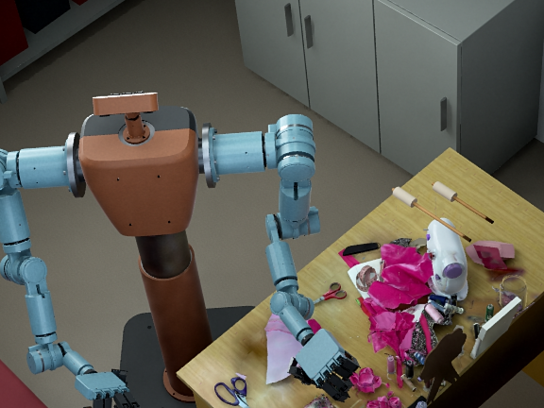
I'd like to know which is nearer the camera: point [485, 115] or point [443, 267].
A. point [443, 267]
B. point [485, 115]
A. point [443, 267]

need distance the black dotted fabric at [417, 334] to point [393, 286]
Give it in m. A rough figure will do.
0.2 meters

How much distance separates the camera from the black dotted fabric at [417, 334]?
A. 14.7 meters
B. 3.7 meters
C. 29.3 meters
D. 7.4 meters
B. 3.7 meters

Is point [457, 189] less than 8 meters from the camera?
A. No
B. Yes
B. Yes

